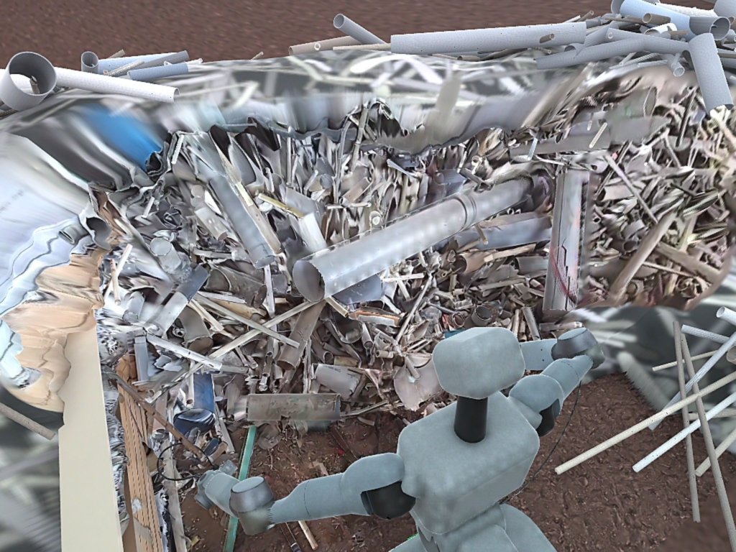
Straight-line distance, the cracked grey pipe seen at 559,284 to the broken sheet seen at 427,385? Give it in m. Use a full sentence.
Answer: The distance separating the cracked grey pipe seen at 559,284 and the broken sheet seen at 427,385 is roughly 0.81 m.
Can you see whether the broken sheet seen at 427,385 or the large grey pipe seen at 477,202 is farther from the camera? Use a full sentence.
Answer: In this photo, of the broken sheet seen at 427,385 and the large grey pipe seen at 477,202, the more distant one is the large grey pipe.
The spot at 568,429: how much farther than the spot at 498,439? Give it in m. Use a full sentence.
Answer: The spot at 568,429 is more remote from the camera than the spot at 498,439 by 0.96 m.
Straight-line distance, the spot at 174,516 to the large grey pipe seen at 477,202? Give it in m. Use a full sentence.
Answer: The segment joining the spot at 174,516 and the large grey pipe seen at 477,202 has a length of 1.77 m.
